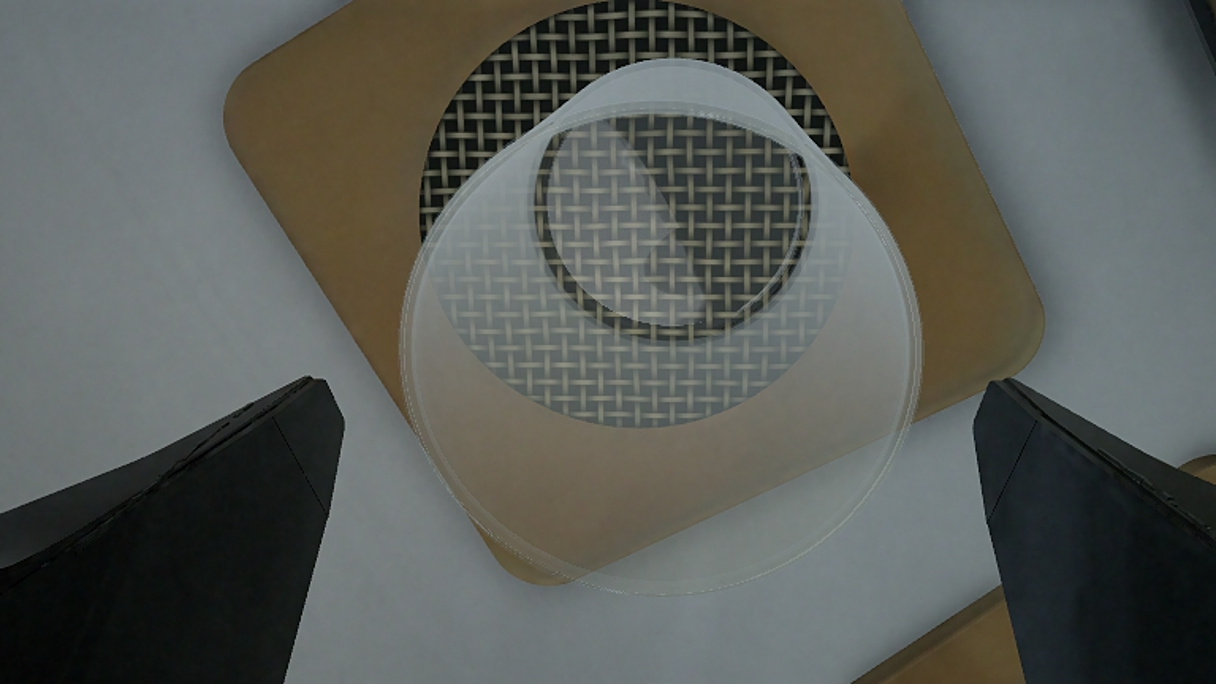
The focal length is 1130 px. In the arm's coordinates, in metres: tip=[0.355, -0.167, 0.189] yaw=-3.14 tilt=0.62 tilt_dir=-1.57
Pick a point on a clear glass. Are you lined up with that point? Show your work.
Clear glass: pixel (634, 246)
Where the gripper would land, going straight down: (666, 203)
Gap right in the picture ~ -0.008 m
Gap up in the picture ~ -0.010 m
Picture right, in the arm's axes = (cos(yaw), sin(yaw)) = (cos(-3.14), sin(-3.14)) = (-1.000, -0.002)
Picture up, in the arm's axes = (-sin(yaw), cos(yaw)) = (0.002, -1.000)
Move = gap right * picture right + gap up * picture up = -0.008 * (-1.000, -0.002) + (-0.010) * (0.002, -1.000) = (0.008, 0.010) m
New position = tip + move = (0.355, -0.167) + (0.008, 0.010) = (0.363, -0.157) m
Length of the move = sqrt(0.008**2 + 0.010**2) = 0.013 m
Lined up (within 0.02 m)? 0.013 < 0.02, so yes
